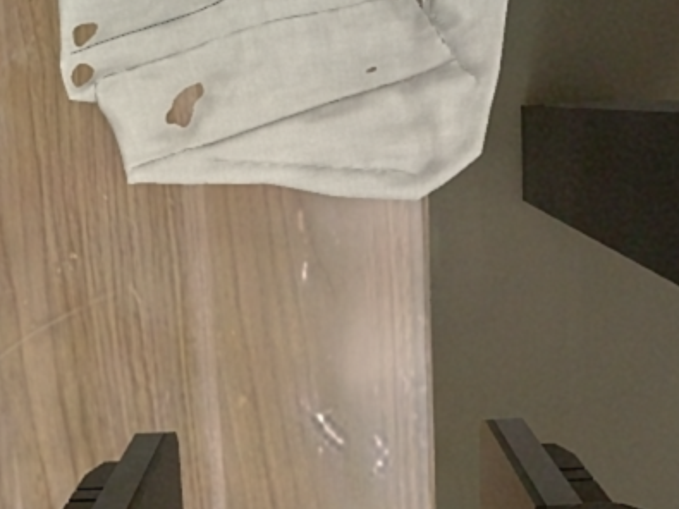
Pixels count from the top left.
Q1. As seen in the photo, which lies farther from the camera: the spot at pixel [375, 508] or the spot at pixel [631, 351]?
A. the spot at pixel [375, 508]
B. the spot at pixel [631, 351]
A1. B

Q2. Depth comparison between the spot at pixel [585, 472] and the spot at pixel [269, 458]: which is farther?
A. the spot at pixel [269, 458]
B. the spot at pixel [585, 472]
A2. A

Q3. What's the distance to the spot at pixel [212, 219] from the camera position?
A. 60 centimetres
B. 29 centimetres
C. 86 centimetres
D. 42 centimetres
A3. D

